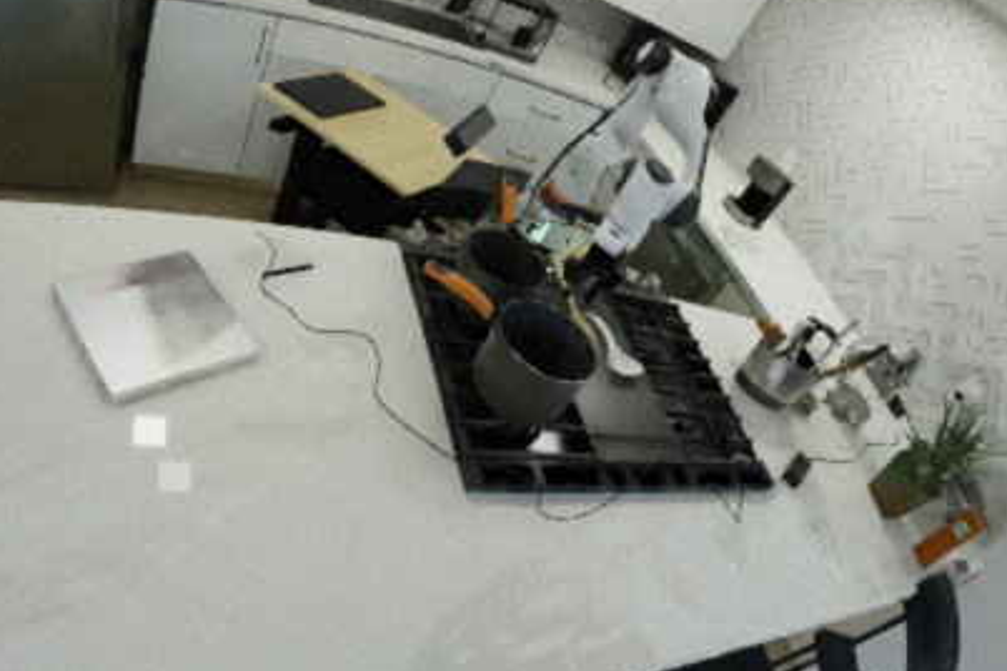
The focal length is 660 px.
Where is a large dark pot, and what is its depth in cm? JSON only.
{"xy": [539, 354], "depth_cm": 120.2}
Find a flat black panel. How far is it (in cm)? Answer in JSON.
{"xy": [339, 88], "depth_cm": 208.3}
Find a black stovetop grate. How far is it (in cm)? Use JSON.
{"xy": [449, 259], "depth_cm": 132.9}
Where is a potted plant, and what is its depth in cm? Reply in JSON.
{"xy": [915, 469], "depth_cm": 139.1}
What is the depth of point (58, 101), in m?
1.971
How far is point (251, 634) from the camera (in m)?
0.767
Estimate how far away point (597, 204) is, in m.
2.767
